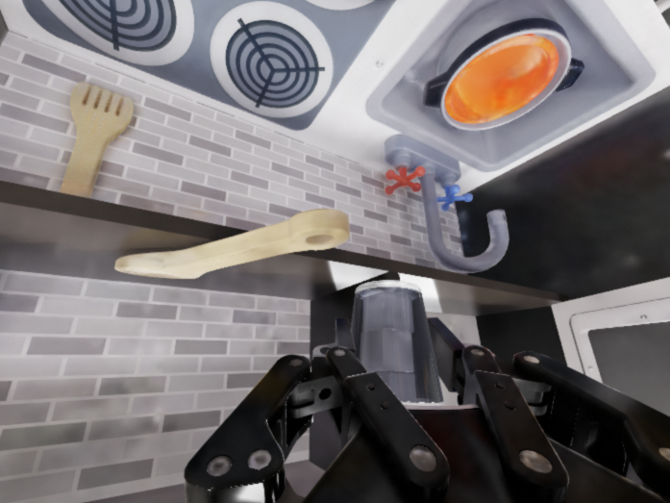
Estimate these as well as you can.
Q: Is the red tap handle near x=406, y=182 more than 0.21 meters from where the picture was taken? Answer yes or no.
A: yes
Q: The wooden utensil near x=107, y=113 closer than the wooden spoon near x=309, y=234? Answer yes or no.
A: no
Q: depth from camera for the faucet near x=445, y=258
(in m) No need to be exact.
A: about 0.35 meters
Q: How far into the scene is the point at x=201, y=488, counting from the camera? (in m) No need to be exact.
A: about 0.06 meters
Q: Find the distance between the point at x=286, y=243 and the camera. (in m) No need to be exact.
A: about 0.13 meters
